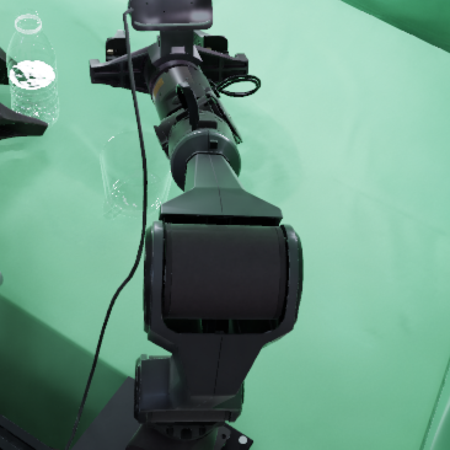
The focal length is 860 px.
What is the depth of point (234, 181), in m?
0.604
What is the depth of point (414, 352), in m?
1.020
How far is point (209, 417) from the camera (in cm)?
78.0
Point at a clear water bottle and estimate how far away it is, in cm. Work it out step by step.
Position in the image: (32, 84)
Edges: (7, 70), (56, 66)
Size in pixels = √((56 - 7)² + (70 - 66)²) = 49 px
Real size ≈ 5.9 cm
Depth = focal length × real size / size in pixels = 860 × 5.9 / 49 = 103.6 cm
